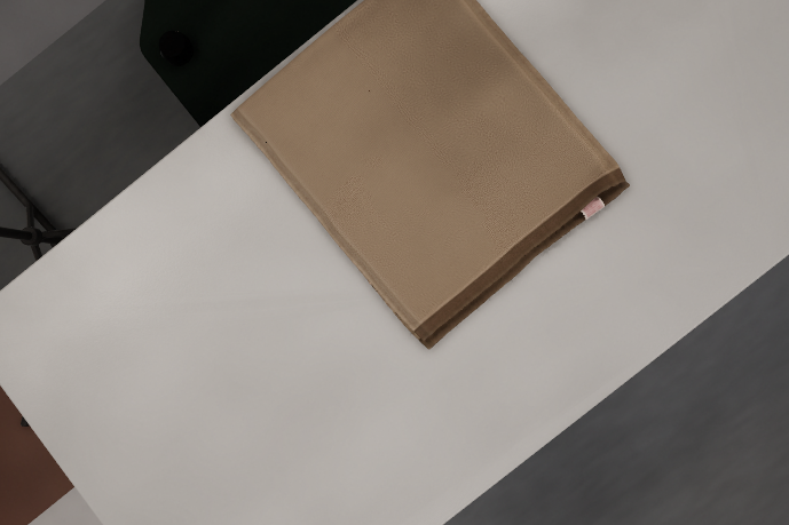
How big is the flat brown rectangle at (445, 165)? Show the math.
Real span: about 39.1 cm
Endpoints: (331, 27), (527, 264)
Span in pixels = sqrt((527 - 331)^2 + (264 - 27)^2) = 308 px
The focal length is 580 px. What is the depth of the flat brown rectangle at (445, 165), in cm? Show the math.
Distance = focal length * real span / span in pixels = 580 * 39.1 / 308 = 73.6 cm
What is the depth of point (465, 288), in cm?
72.7
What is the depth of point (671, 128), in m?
0.73
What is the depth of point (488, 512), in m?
1.50
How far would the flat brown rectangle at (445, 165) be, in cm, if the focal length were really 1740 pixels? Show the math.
Distance = focal length * real span / span in pixels = 1740 * 39.1 / 308 = 220.9 cm
